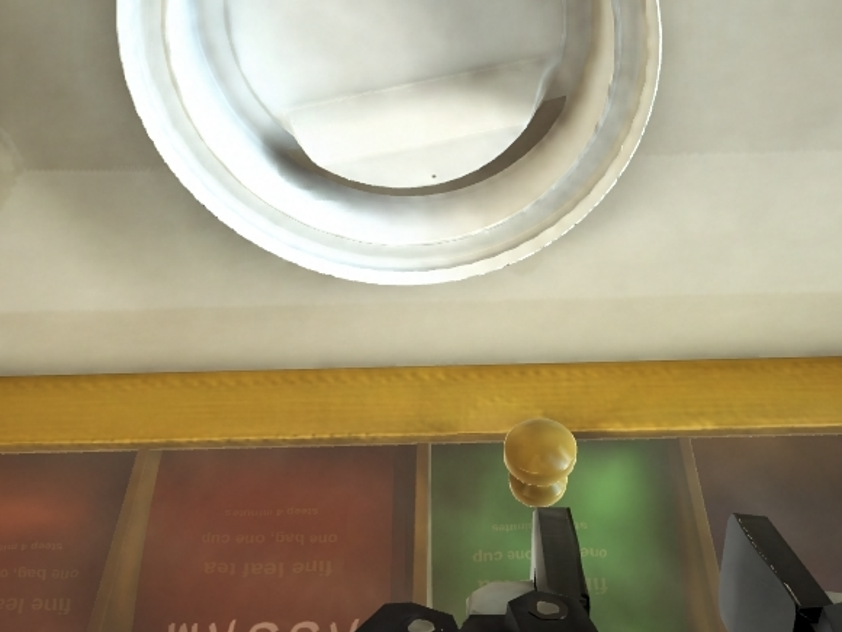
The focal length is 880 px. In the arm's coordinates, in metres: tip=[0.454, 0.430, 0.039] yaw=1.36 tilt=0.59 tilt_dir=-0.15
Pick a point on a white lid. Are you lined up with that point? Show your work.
White lid: pixel (323, 28)
Where the gripper would land: (602, 300)
Error right in the picture ~ -0.062 m
Error up in the picture ~ 0.071 m
Picture right, in the arm's axes = (cos(yaw), sin(yaw)) = (cos(1.36), sin(1.36)) = (0.209, 0.978)
Picture up, in the arm's axes = (-sin(yaw), cos(yaw)) = (-0.978, 0.209)
Move = error right * picture right + error up * picture up = -0.062 * (0.209, 0.978) + 0.071 * (-0.978, 0.209) = (-0.082, -0.046) m
New position = tip + move = (0.454, 0.430) + (-0.082, -0.046) = (0.372, 0.384) m
Length of the move = sqrt((-0.082)**2 + (-0.046)**2) = 0.094 m
Lined up (within 0.02 m)? 0.094 >= 0.02, so no
